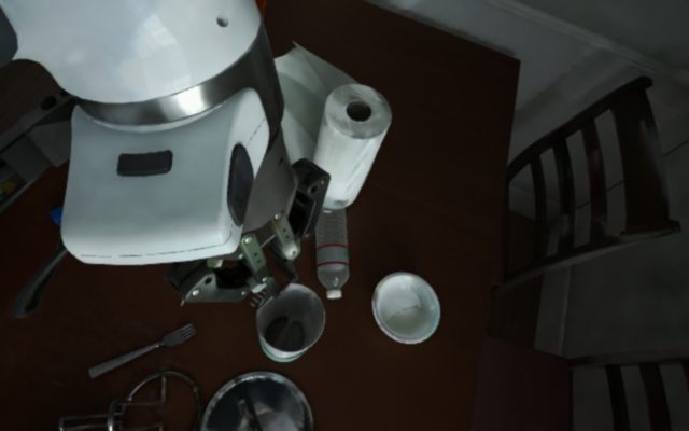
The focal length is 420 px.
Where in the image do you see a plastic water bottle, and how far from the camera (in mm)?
(333, 233), 838 mm

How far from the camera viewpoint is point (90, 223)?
15.5cm

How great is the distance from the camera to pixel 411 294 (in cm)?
85.6

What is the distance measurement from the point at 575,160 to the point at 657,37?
0.525m

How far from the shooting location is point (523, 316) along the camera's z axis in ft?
5.689

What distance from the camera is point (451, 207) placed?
98.8 centimetres

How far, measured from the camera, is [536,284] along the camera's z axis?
1.803 m

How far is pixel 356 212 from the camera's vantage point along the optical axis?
93.8cm

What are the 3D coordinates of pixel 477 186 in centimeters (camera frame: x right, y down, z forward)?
(32.3, -6.9, 102.4)

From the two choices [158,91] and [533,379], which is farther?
[533,379]

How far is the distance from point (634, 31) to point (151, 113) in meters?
1.337

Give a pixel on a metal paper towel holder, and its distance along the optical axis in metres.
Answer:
(111,416), 0.469 metres

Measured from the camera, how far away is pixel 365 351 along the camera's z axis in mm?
821

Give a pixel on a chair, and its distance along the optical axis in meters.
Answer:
(654,200), 0.894 meters

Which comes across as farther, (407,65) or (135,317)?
(407,65)

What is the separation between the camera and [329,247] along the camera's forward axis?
828 mm

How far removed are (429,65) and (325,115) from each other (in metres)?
0.594

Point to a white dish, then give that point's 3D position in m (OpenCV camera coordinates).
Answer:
[404,302], at (0.120, 0.174, 0.847)

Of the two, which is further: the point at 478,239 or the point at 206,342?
the point at 478,239

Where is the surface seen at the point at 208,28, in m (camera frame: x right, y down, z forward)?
(-0.049, -0.067, 0.152)

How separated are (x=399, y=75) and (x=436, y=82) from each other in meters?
0.102
